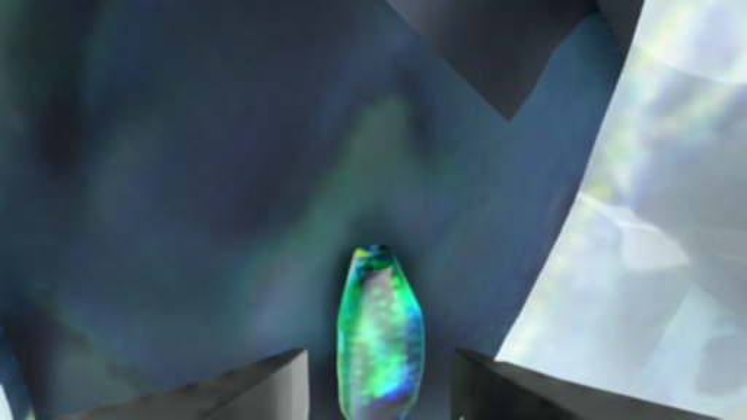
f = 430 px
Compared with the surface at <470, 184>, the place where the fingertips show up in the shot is lower.
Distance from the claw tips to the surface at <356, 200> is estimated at 3.6cm.
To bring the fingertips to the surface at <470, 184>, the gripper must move 1.8cm right, 3.8cm up and 0.8cm forward.
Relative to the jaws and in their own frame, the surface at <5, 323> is 7.7cm left, 0.9cm up and 0.6cm forward.
